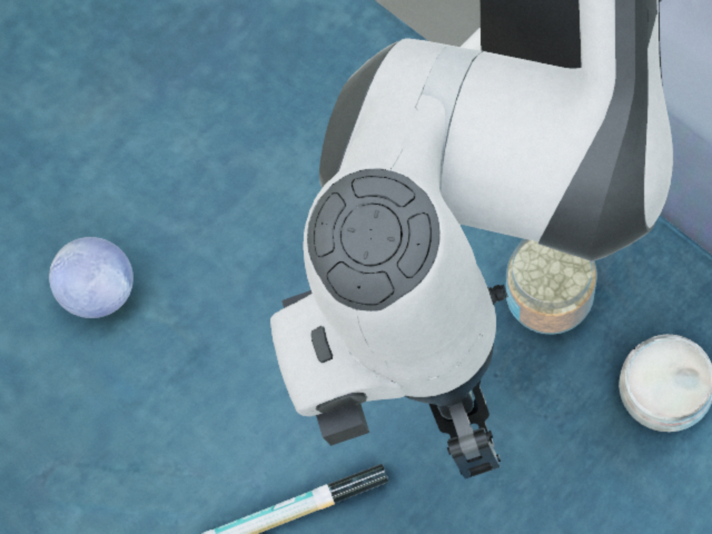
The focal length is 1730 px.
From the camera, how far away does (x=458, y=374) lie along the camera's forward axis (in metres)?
0.995

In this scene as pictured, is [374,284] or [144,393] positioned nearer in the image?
[374,284]

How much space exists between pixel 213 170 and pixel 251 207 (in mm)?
46

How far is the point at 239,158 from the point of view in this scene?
1.405 metres

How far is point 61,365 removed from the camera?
4.442ft

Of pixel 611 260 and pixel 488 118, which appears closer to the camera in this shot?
pixel 488 118

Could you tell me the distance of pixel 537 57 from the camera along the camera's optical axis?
1.725 metres

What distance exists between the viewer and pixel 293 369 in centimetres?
101.5

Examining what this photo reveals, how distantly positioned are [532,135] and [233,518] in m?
0.511

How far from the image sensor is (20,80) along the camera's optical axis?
144.5 cm

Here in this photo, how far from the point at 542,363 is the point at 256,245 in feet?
0.807

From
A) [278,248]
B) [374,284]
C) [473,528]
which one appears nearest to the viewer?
[374,284]

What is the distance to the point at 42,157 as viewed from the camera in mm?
1419

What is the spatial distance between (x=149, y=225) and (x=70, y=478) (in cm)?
21.4

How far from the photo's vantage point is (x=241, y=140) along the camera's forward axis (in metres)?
1.411

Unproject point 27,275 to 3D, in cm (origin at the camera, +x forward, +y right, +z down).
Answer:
(138.3, -26.3, 0.7)

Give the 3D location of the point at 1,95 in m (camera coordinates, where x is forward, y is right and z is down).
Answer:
(1.442, -0.295, -0.143)

